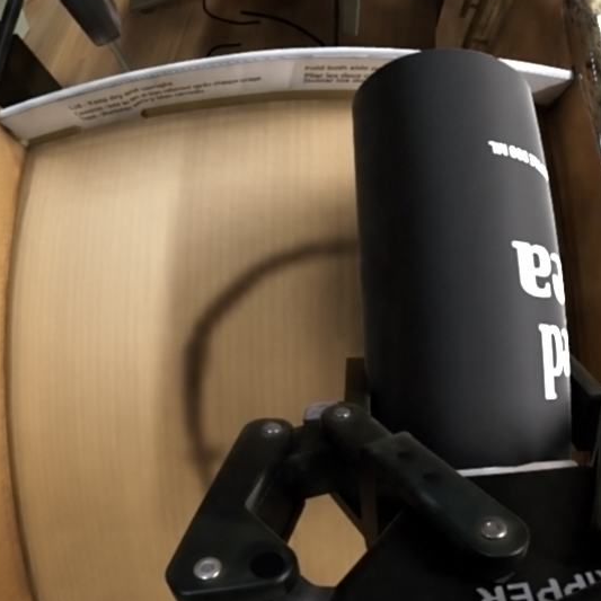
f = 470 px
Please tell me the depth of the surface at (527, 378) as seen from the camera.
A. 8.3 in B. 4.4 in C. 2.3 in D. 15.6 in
B

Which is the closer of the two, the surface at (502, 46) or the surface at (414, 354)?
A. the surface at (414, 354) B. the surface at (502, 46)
A

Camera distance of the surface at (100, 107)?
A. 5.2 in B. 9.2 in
B

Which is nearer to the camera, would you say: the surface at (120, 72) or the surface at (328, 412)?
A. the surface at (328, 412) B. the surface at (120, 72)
A

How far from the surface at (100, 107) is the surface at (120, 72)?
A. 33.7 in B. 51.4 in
B

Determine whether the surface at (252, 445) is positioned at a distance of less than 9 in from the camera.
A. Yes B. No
A

